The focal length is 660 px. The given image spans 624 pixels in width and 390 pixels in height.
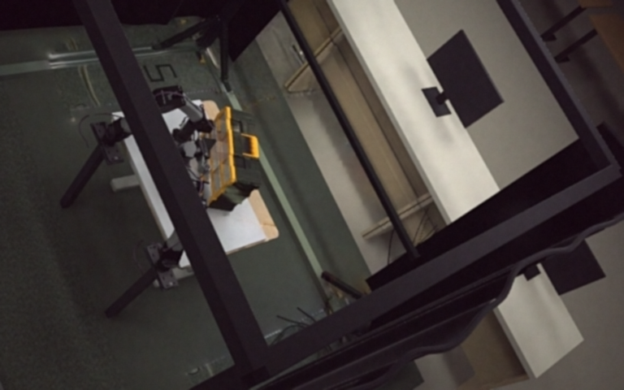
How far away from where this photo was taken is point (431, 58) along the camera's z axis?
4396 millimetres

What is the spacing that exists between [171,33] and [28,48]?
978 millimetres

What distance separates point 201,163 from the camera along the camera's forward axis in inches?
112.80

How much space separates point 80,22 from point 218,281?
2948 mm

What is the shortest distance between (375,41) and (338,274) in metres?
1.553

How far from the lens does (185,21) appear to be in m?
4.533

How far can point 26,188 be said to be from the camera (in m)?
3.370

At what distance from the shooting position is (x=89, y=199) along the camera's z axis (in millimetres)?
3542

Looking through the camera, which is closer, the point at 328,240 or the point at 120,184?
the point at 120,184

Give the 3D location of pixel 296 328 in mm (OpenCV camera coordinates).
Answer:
(-89, 790, 3928)

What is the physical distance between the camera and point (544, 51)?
2809mm

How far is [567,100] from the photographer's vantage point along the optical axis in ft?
9.073

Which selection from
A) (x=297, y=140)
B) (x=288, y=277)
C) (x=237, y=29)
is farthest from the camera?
(x=297, y=140)

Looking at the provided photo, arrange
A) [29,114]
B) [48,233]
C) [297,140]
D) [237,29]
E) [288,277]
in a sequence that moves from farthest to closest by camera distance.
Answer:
[297,140] > [237,29] > [288,277] > [29,114] > [48,233]

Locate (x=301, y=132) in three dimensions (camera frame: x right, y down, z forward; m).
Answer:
(-0.072, -0.439, 4.694)

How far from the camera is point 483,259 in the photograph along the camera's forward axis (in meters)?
3.447

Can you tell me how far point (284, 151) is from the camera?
451.7 cm

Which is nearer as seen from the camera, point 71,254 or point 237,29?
point 71,254

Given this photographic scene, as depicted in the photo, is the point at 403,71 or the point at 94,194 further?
the point at 403,71

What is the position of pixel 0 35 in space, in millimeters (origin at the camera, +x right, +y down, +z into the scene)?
(-1725, -884, 3677)

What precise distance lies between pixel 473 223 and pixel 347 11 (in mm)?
1739

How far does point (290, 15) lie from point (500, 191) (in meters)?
1.599

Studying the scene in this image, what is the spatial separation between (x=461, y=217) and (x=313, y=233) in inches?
46.61
